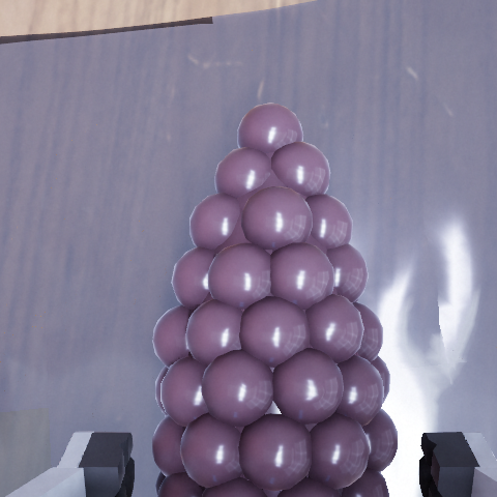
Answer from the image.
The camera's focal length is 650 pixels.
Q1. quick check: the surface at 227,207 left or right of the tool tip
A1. left

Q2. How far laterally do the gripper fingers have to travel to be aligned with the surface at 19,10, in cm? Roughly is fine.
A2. left 9

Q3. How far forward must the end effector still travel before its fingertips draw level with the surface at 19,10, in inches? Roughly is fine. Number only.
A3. 4

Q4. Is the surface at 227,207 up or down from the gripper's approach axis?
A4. up

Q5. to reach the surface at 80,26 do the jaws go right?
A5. no

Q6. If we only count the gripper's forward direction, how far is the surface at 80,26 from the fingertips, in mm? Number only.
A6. 96

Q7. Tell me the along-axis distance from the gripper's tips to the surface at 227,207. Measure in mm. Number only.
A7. 9

